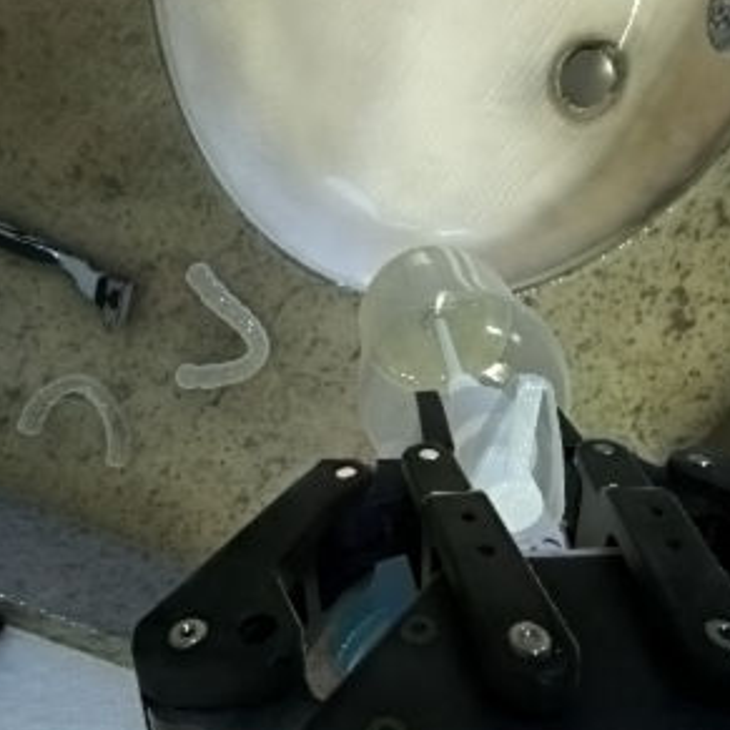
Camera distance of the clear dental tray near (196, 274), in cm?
The depth of the clear dental tray near (196, 274) is 33.2 cm.
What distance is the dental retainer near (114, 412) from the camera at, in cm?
The dental retainer near (114, 412) appears at a camera distance of 35.9 cm.
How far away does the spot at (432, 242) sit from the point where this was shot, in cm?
The spot at (432, 242) sits 44.5 cm from the camera.
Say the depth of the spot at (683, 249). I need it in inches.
The spot at (683, 249) sits 13.3 in from the camera.
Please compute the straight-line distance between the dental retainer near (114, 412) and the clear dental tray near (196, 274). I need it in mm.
The dental retainer near (114, 412) and the clear dental tray near (196, 274) are 104 mm apart.
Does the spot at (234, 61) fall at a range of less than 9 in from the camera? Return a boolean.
False
